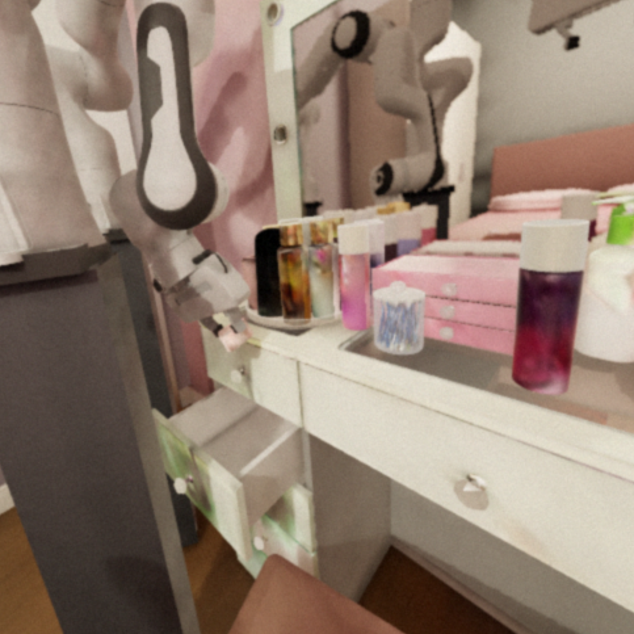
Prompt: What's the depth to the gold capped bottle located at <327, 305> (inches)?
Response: Around 23.2 inches.

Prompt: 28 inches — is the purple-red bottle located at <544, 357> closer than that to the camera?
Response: Yes.

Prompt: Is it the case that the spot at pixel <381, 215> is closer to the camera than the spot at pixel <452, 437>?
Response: No.

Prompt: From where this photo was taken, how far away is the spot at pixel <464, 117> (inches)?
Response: Around 21.2 inches.

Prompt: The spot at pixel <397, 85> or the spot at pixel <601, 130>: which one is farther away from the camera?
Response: The spot at pixel <397, 85>.

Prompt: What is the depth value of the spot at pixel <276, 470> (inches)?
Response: Around 22.6 inches.

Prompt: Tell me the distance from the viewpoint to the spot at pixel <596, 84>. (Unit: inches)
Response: Around 18.3 inches.

